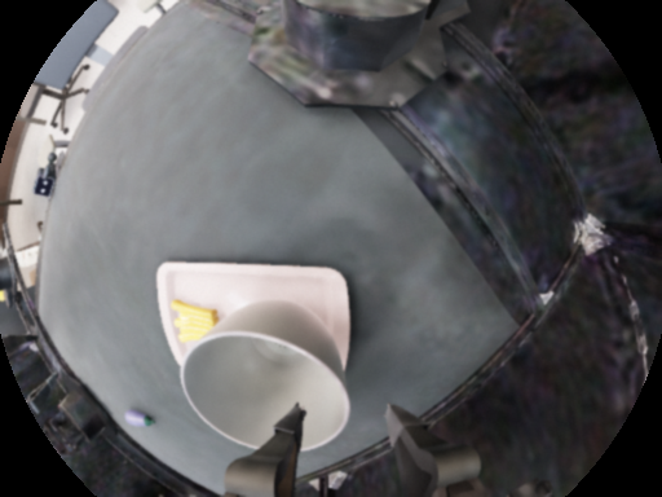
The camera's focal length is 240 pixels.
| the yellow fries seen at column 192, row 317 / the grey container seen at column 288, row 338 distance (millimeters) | 166 |
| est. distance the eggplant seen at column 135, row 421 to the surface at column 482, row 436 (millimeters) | 575 |
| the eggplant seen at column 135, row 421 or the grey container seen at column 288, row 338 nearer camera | grey container |
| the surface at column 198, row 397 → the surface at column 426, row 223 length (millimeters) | 260 |
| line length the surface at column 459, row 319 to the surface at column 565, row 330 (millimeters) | 171 |
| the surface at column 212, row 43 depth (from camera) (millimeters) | 188 |
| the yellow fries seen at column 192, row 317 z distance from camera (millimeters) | 224 |
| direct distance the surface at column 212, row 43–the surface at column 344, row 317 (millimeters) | 365 |
